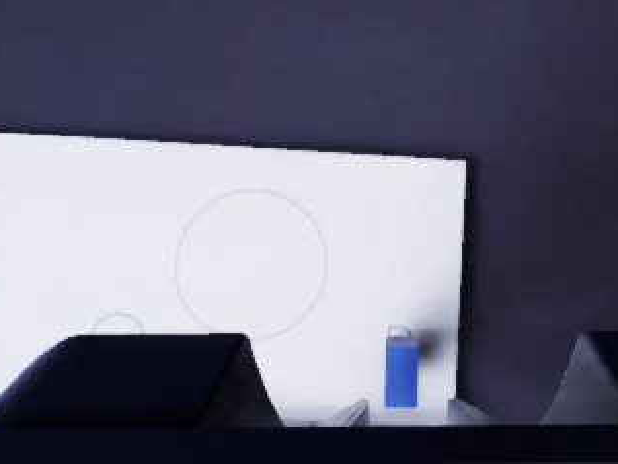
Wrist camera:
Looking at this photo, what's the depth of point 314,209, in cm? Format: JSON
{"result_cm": 19.5}
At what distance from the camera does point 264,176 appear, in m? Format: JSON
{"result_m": 0.200}
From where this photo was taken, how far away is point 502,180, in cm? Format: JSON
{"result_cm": 18.4}
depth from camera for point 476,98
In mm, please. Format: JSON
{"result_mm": 186}
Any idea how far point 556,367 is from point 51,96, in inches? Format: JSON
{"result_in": 9.9}
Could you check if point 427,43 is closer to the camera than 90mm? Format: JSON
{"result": false}
